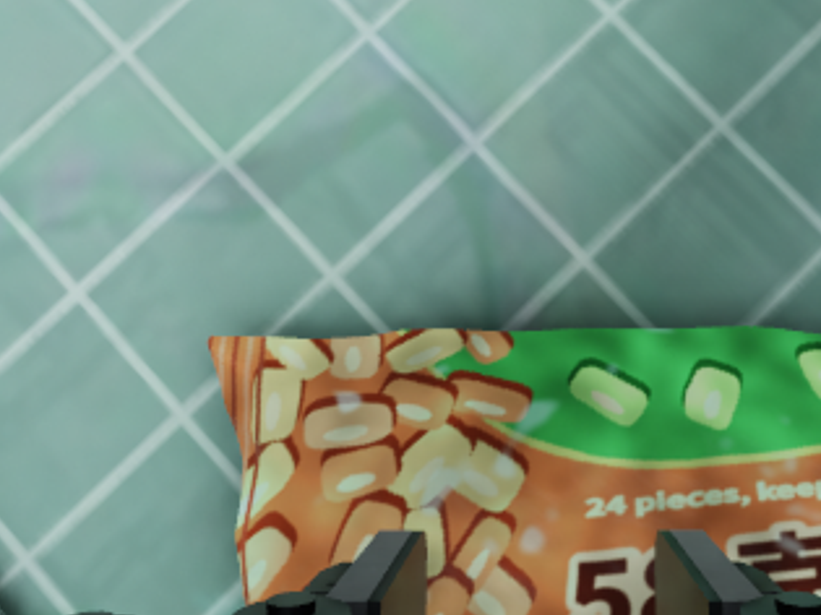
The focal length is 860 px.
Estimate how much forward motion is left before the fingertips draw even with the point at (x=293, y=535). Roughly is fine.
5 cm
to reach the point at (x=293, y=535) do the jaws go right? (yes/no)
No
